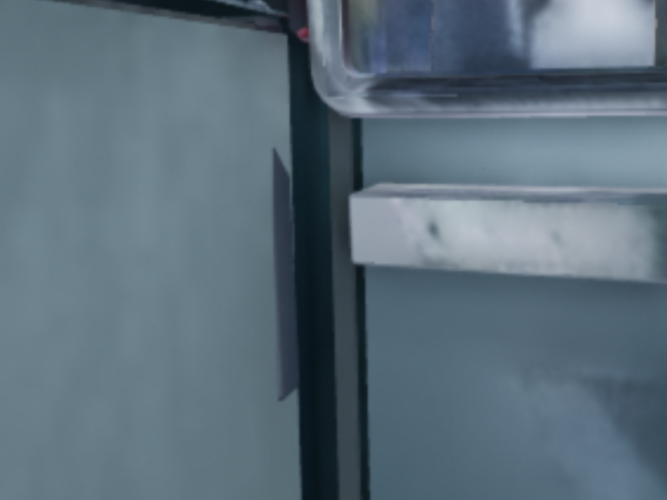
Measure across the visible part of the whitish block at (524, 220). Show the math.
Physical size ≈ 4.2 cm
Endpoints: (523, 275), (525, 186)
Size in pixels = √((525 - 523)² + (275 - 186)²) = 89 px
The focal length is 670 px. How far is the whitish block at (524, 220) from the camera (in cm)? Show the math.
Distance from the camera = focal length × physical size / size in pixels = 670 × 4.2 / 89 = 31.6 cm
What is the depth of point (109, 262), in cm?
25.0
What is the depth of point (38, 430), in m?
0.223
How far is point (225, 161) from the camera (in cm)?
31.5
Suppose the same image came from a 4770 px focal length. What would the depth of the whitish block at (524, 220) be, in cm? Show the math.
Distance from the camera = focal length × physical size / size in pixels = 4770 × 4.2 / 89 = 225.1 cm
